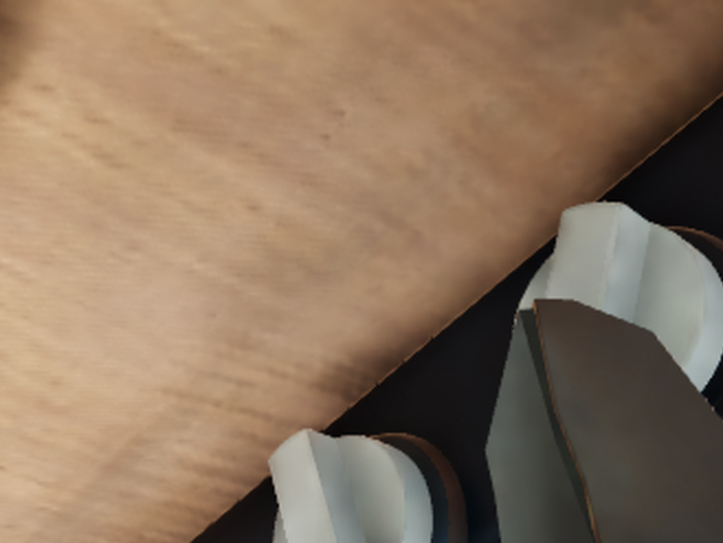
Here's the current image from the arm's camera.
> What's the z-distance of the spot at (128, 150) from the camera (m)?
0.126
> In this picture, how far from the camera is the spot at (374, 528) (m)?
0.145
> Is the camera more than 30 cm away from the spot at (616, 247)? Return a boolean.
False
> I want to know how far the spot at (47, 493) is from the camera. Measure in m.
0.168
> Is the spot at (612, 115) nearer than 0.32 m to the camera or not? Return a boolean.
True
